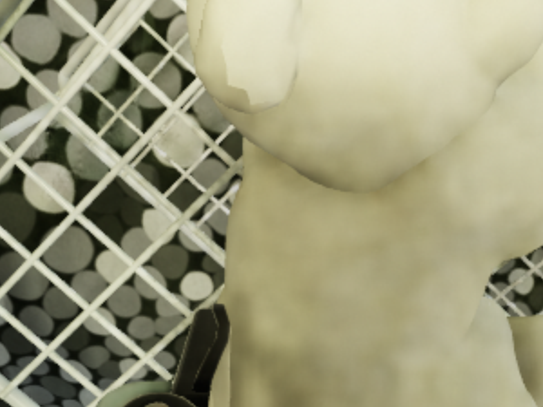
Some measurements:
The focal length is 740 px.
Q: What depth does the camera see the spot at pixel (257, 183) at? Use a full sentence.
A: The spot at pixel (257, 183) has a depth from the camera of 7.0 in.
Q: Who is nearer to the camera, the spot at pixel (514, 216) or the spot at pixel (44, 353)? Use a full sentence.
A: Of the spot at pixel (514, 216) and the spot at pixel (44, 353), the lower depth value goes to the spot at pixel (514, 216).
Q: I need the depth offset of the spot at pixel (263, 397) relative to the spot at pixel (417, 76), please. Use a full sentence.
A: Behind the spot at pixel (417, 76), at a greater camera distance, sits the spot at pixel (263, 397), by 1.1 in.
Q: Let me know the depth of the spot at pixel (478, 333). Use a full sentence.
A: The camera's distance to the spot at pixel (478, 333) comes out to 7.6 in.
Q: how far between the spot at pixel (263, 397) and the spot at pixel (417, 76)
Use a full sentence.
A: The actual distance between the spot at pixel (263, 397) and the spot at pixel (417, 76) is close to 3.2 in.
